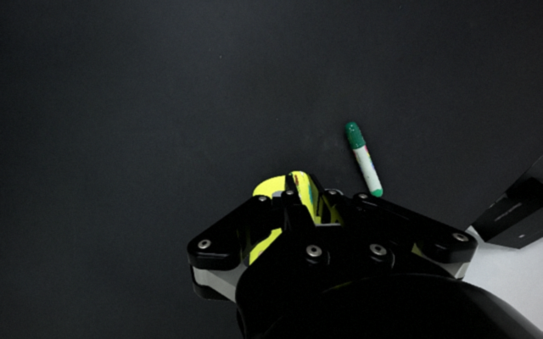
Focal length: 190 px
Distance of point x=222, y=66 relative to the green marker located at x=376, y=188? Tell me briefly. -> 25.7 centimeters or so.
depth check: the green marker located at x=376, y=188 vs point x=222, y=66, which is farther
Tell me briefly. -> The more distant is the green marker located at x=376, y=188.
how far between point x=352, y=8 and point x=299, y=268
Tell me briefly. -> 27.4 centimeters or so.
How much deeper does point x=352, y=8 sit in the image than point x=239, y=292? Tell me briefly. -> Roughly 14.9 centimeters farther from the camera.
Is point x=417, y=96 more than 50 centimeters from where the picture was taken? (Y/N) -> N
how far is it point x=110, y=302 to point x=417, y=96
Tell me briefly. -> Estimated: 55.3 centimeters.
does the camera sit more than 24 centimeters from point x=537, y=187
(Y/N) -> Y
please estimate depth for point x=299, y=268
Tell me briefly. -> Maybe 7.4 centimeters.
